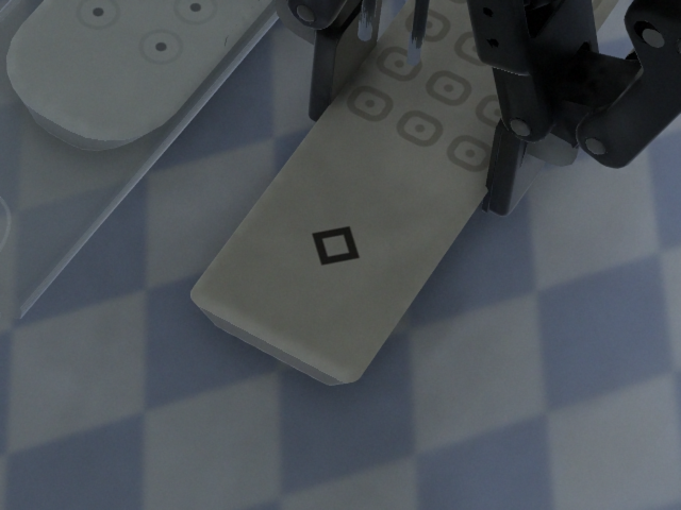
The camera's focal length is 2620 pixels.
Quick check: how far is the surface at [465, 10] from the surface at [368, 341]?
9.9 cm.
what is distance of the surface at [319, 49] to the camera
60.7 cm.
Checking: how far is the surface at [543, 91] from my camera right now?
57.2 cm.
